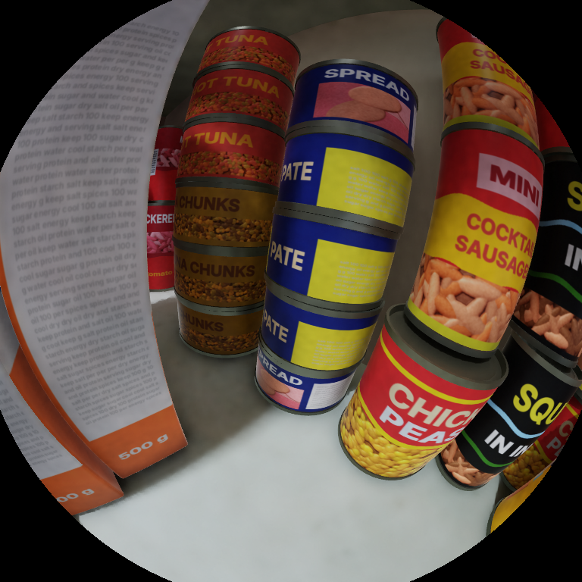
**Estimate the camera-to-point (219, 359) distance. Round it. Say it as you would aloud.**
fourteen centimetres

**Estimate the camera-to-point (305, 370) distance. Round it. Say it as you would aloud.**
ten centimetres

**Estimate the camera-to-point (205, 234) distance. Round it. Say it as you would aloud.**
eleven centimetres

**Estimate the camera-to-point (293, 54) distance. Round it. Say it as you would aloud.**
eight centimetres

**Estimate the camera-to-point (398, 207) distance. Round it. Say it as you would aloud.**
seven centimetres

